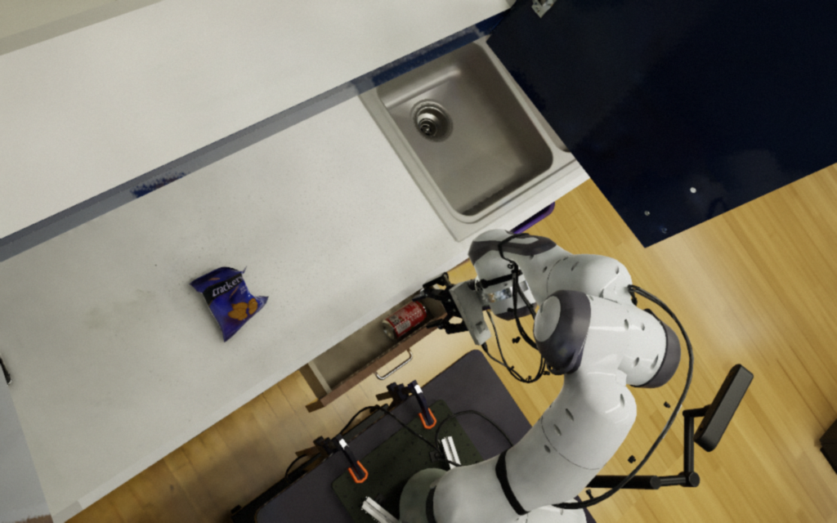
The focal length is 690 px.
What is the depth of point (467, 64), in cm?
194.0
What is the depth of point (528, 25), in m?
1.050
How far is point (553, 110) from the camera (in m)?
1.112
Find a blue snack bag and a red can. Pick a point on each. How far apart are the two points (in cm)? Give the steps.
Blue snack bag: at (225, 295), depth: about 138.1 cm
Red can: at (411, 316), depth: about 169.1 cm
Difference across the image: about 37.5 cm
Depth difference = 169.1 - 138.1 = 31.0 cm
Distance = sqrt(difference across the image^2 + depth difference^2) = sqrt(37.5^2 + 31.0^2) = 48.7 cm
